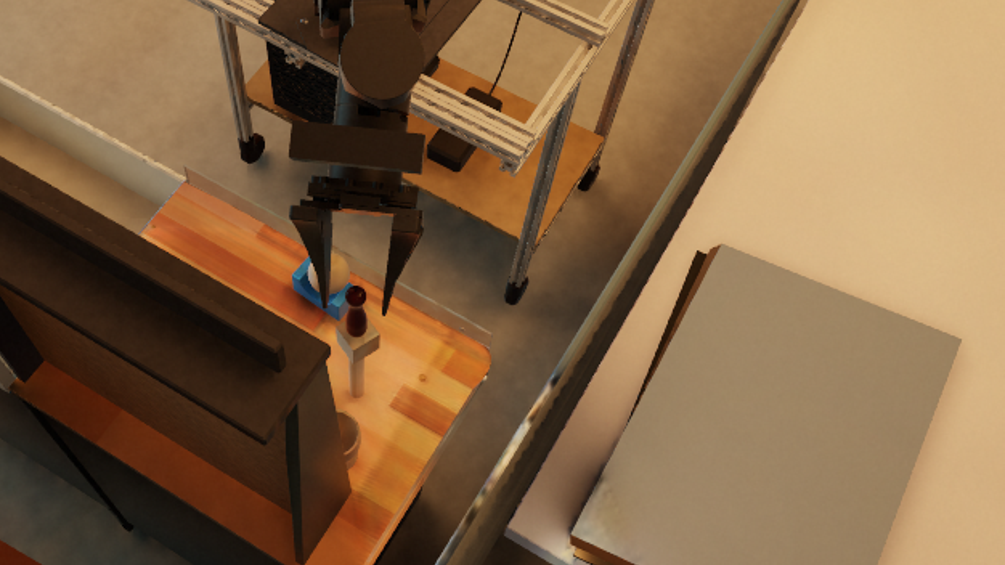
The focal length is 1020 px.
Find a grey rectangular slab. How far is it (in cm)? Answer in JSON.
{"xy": [842, 387], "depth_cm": 83.2}
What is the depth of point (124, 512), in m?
1.389
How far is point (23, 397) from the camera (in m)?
1.007
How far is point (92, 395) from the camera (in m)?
1.009
